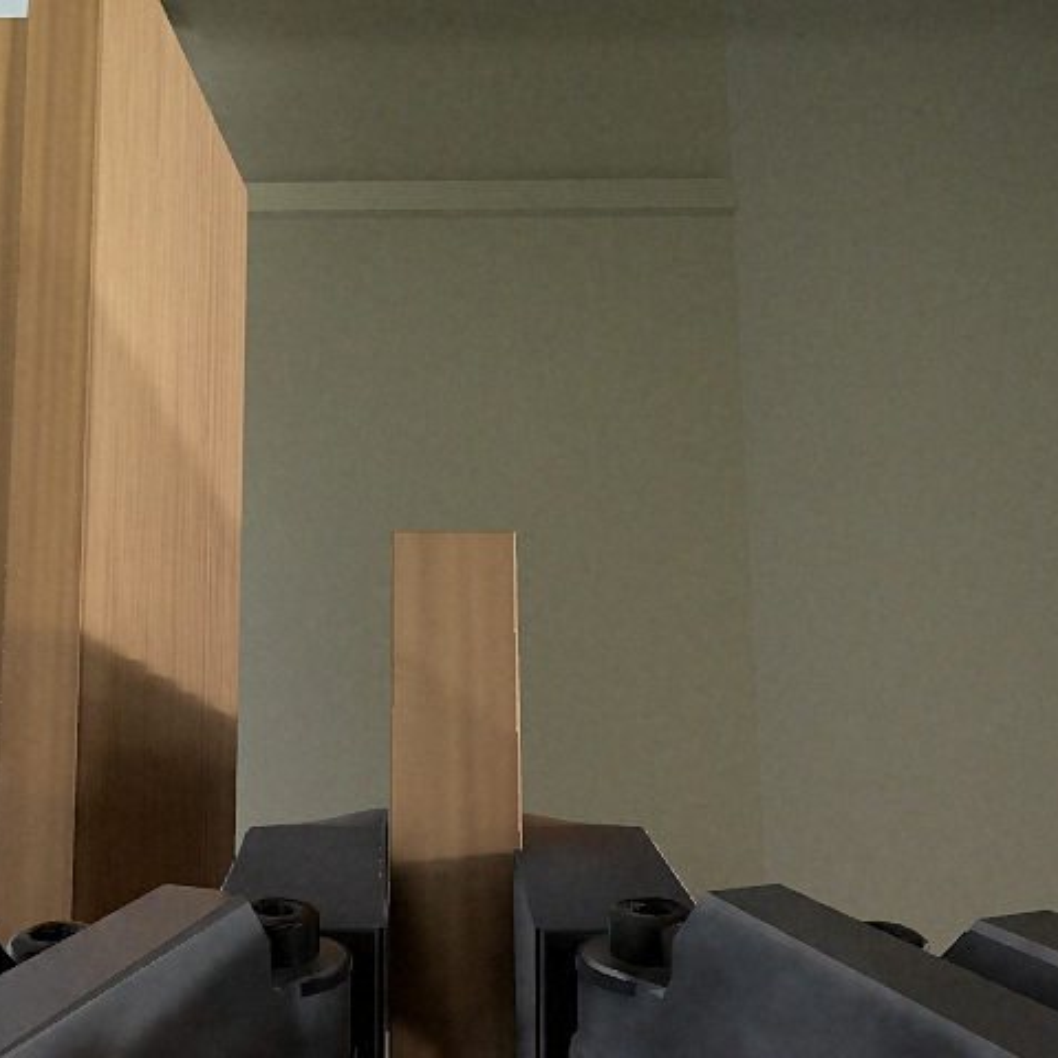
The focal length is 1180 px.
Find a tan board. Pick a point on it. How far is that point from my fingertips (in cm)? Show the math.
Where the fingertips would meet: at (437, 844), depth ≈ 14.2 cm
Tan board: at (477, 600), depth ≈ 10.5 cm
Forward = object depth - fingertip depth = 10.5 - 14.2 = -3.7 cm
Right of the fingertips ≈ 0.3 cm
Down from the fingertips ≈ -3.2 cm
Straight-line distance = √(forward² + right² + down²) = √((-3.7)² + 0.3² + (-3.2)²) = 4.9 cm
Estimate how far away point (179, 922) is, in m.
0.059
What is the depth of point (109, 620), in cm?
18.3
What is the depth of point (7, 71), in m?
0.179
